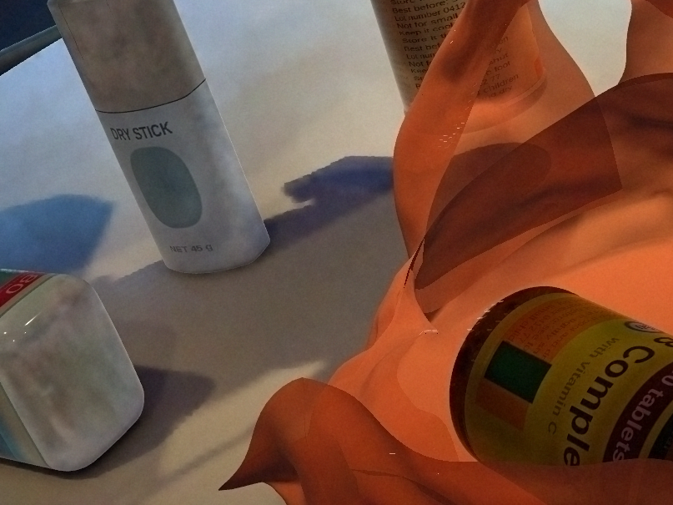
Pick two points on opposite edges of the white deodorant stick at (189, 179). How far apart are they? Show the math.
True size: about 4.5 cm
Opposite edges: (136, 201), (238, 159)
Apparent size = sqrt((238 - 136)^2 + (201 - 159)^2) = 110 px
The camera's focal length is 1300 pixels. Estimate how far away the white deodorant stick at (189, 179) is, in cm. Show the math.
Depth = focal length * true size / apparent size = 1300 * 4.5 / 110 = 53.2 cm
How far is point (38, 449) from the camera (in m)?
0.407
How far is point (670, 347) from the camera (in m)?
0.294
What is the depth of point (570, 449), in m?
0.289
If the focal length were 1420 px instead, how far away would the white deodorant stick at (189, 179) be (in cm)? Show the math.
Depth = focal length * true size / apparent size = 1420 * 4.5 / 110 = 58.1 cm
